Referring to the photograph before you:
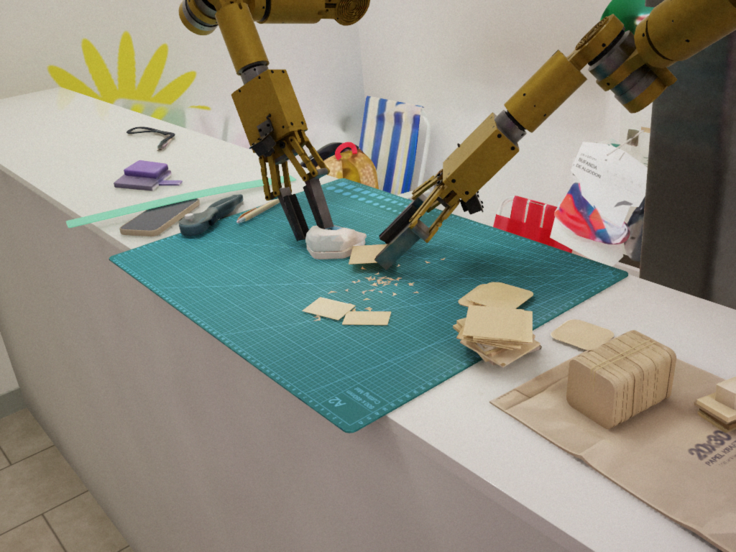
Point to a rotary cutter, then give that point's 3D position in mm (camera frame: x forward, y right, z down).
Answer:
[198,223], at (1192, -264, -81)

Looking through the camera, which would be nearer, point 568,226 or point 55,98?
point 568,226

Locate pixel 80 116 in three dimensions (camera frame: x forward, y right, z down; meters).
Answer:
(2.068, -0.778, -0.433)

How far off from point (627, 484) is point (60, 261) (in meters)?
1.29

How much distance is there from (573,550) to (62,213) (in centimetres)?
116.6

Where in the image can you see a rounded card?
(567, 330)

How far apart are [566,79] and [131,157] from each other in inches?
41.92

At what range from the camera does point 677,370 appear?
30.09 inches

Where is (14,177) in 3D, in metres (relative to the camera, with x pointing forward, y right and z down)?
(1.634, -0.756, -0.212)

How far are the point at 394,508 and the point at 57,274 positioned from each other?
1121 mm

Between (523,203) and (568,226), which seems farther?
(523,203)

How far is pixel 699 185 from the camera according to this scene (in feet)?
3.92

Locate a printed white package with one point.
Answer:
(599, 215)

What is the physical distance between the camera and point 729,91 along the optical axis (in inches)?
43.68

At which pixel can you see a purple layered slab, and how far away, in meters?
[142,181], 1.456 meters

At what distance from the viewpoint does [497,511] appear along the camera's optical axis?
65.4 centimetres

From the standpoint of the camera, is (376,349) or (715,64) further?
(715,64)

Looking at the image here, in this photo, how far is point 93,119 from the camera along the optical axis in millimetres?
2015

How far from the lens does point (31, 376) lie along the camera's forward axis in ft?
7.83

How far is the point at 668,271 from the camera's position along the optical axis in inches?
51.13

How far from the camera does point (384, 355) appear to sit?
2.748ft
